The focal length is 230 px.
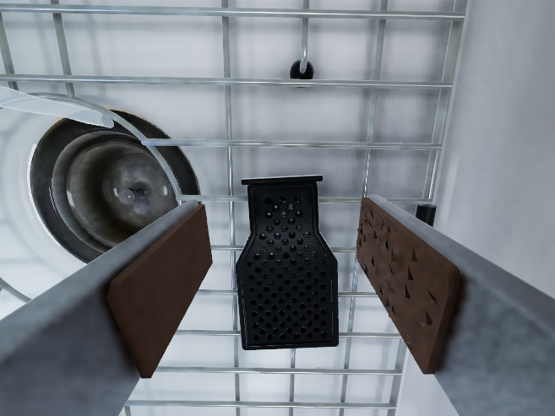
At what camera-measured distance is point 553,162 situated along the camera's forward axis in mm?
94

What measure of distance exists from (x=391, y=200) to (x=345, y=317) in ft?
0.302

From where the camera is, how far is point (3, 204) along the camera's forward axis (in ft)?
0.500

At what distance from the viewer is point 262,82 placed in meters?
0.107

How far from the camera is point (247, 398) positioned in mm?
183

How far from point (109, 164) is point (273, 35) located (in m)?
0.144

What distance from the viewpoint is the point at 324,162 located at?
13.7 centimetres

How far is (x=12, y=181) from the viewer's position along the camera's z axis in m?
0.149

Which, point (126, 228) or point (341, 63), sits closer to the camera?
point (341, 63)

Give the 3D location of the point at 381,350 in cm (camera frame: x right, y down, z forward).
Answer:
(7.5, 10.3, 16.6)

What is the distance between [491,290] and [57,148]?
0.677 feet

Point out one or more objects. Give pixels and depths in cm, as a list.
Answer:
- black perforated plate [307, 316]: 12.3 cm
- stainless sink grid [424, 213]: 11.9 cm

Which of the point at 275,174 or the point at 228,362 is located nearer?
the point at 275,174

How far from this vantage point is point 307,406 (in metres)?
0.149

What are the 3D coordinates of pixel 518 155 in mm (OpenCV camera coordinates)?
(114, -25, 109)

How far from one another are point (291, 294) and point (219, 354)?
0.098 metres

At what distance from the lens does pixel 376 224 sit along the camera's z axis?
0.071 meters

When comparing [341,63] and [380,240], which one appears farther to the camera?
[341,63]
